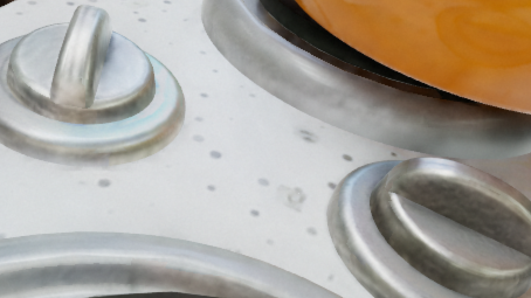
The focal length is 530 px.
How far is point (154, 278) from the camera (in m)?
0.087
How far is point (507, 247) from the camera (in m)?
0.109
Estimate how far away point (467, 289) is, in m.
0.104
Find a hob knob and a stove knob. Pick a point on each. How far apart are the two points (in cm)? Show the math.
Hob knob: at (447, 216), depth: about 11.2 cm
Stove knob: at (78, 76), depth: about 11.7 cm
Difference across the image: about 8.5 cm
Depth difference = 11.7 - 11.2 = 0.5 cm
Distance = sqrt(difference across the image^2 + depth difference^2) = sqrt(8.5^2 + 0.5^2) = 8.5 cm
